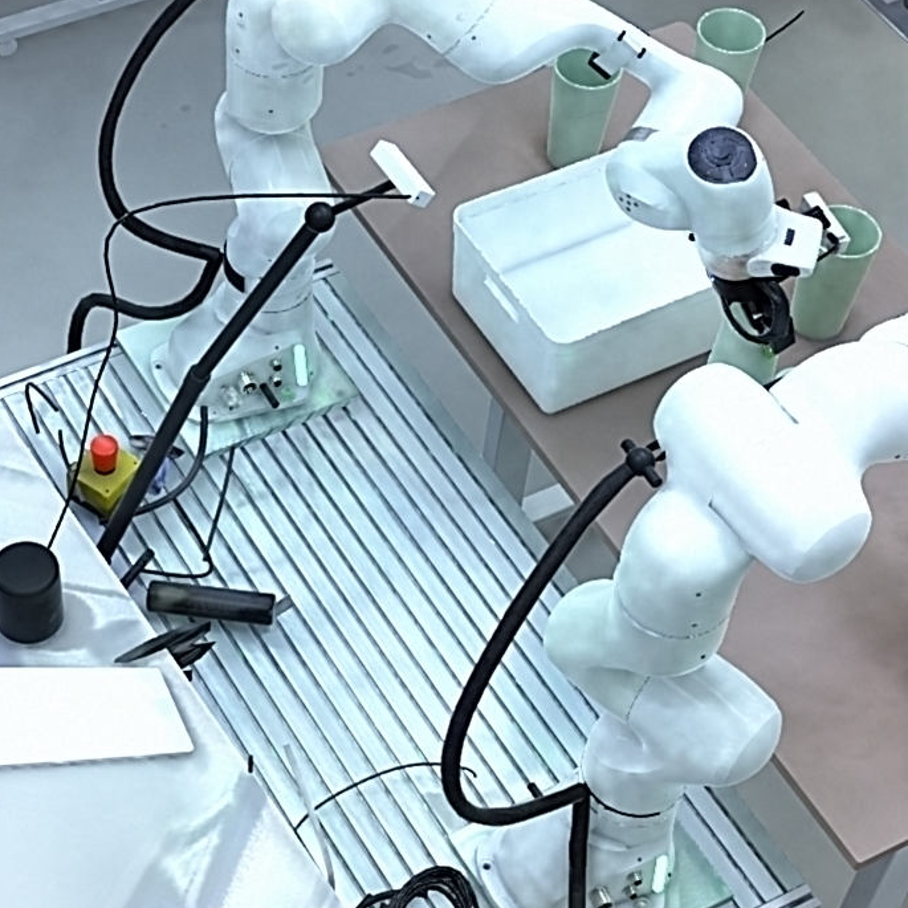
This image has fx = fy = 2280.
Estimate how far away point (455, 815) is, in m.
2.586
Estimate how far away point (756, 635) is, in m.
2.570
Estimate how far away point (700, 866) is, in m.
2.536
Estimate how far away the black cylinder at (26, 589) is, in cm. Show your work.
Physical span ≈ 12.0 cm
Opposite edges: (23, 540), (31, 643)
Span in pixels = sqrt((31 - 23)^2 + (643 - 540)^2) = 103 px
Distance = focal length * physical span / span in pixels = 2280 * 12.0 / 103 = 265.6 cm
